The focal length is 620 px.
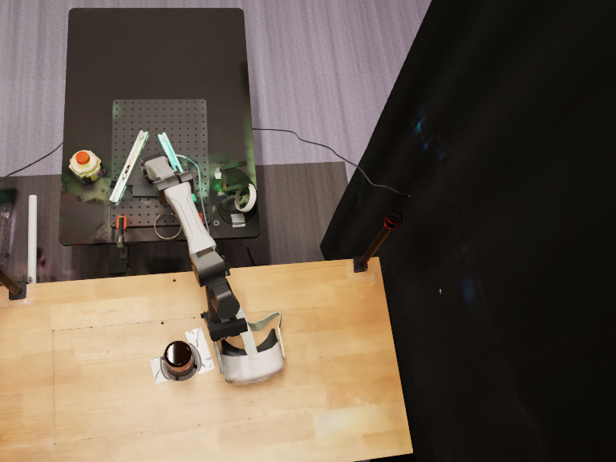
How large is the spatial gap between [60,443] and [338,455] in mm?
747

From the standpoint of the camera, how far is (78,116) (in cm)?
201.7

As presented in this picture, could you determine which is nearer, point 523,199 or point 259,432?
point 523,199

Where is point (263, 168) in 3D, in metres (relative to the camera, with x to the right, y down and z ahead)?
(-0.215, -0.300, 2.987)

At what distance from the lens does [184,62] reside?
7.058 feet

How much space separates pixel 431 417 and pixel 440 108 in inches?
34.14

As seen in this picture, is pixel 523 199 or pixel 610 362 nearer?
pixel 610 362

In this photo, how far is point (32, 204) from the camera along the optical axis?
2.729 m

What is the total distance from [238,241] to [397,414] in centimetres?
129.0

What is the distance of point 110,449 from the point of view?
164.6cm

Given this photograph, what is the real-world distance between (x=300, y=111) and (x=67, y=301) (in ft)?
5.617

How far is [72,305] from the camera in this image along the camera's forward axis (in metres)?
1.774

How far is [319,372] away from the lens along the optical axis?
5.896 feet

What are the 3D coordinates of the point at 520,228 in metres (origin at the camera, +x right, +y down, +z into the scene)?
(0.405, -0.004, 1.180)

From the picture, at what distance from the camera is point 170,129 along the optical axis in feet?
6.666

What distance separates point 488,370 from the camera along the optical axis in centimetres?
136.4
